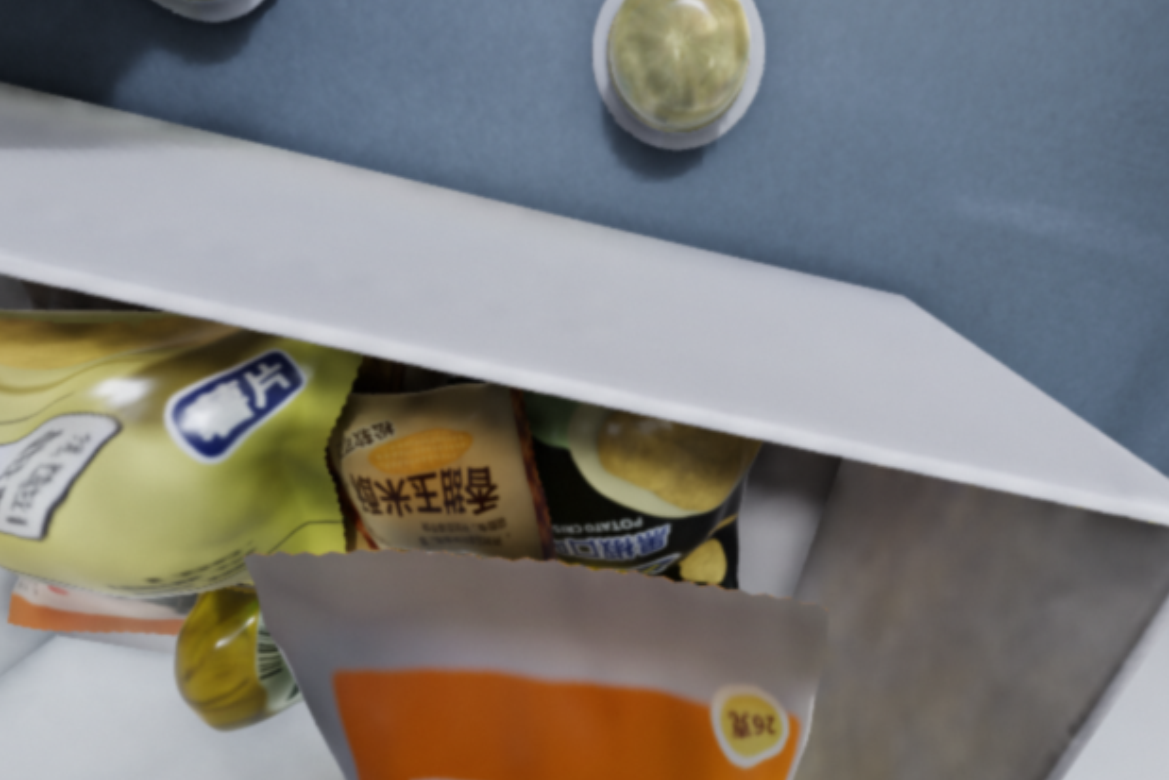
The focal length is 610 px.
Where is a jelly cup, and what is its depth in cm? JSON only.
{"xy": [678, 68], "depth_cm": 14.1}
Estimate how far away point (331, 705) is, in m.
0.085
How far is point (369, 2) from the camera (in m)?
0.166
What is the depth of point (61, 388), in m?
0.129
